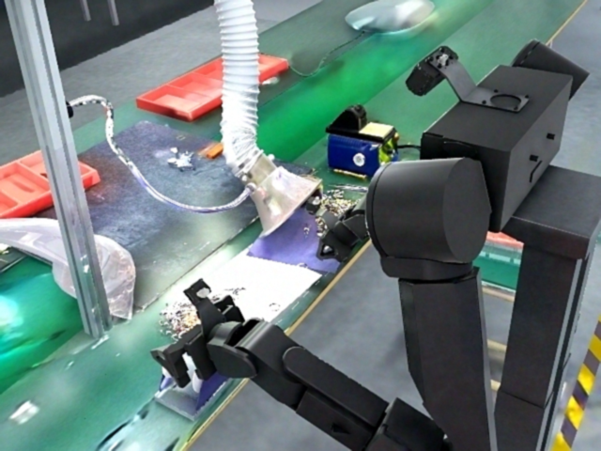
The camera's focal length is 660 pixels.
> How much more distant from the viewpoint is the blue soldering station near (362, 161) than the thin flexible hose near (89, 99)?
0.60 meters more distance.
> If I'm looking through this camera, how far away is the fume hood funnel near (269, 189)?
About 1.50 meters.
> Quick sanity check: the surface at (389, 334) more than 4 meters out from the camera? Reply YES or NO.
NO
